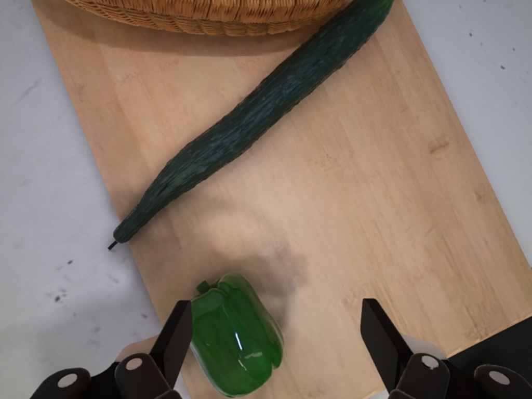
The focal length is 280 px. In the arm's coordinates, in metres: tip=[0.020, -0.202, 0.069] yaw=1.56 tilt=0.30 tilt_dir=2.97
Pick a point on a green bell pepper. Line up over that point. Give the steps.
Green bell pepper: at (225, 339)
Going straight down, the gripper lands at: (265, 266)
Offset right in the picture ~ -0.033 m
Offset up in the picture ~ -0.042 m
Picture right, in the arm's axes = (cos(yaw), sin(yaw)) = (cos(1.56), sin(1.56)) = (0.011, 1.000)
Picture up, in the arm's axes = (-sin(yaw), cos(yaw)) = (-1.000, 0.011)
Move = offset right * picture right + offset up * picture up = -0.033 * (0.011, 1.000) + (-0.042) * (-1.000, 0.011) = (0.042, -0.033) m
New position = tip + move = (0.020, -0.202) + (0.042, -0.033) = (0.062, -0.235) m
Length of the move = sqrt(0.042**2 + (-0.033)**2) = 0.053 m
Lined up to begin with (within 0.02 m)? 0.053 >= 0.02, so no
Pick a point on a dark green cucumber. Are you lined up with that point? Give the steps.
Dark green cucumber: at (224, 133)
Going straight down, the gripper lands at: (265, 266)
Offset right in the picture ~ -0.037 m
Offset up in the picture ~ 0.119 m
Picture right, in the arm's axes = (cos(yaw), sin(yaw)) = (cos(1.56), sin(1.56)) = (0.011, 1.000)
Picture up, in the arm's axes = (-sin(yaw), cos(yaw)) = (-1.000, 0.011)
Move = offset right * picture right + offset up * picture up = -0.037 * (0.011, 1.000) + 0.119 * (-1.000, 0.011) = (-0.119, -0.036) m
New position = tip + move = (0.020, -0.202) + (-0.119, -0.036) = (-0.099, -0.238) m
Length of the move = sqrt((-0.119)**2 + (-0.036)**2) = 0.124 m
Lined up (within 0.02 m)? 0.124 >= 0.02, so no
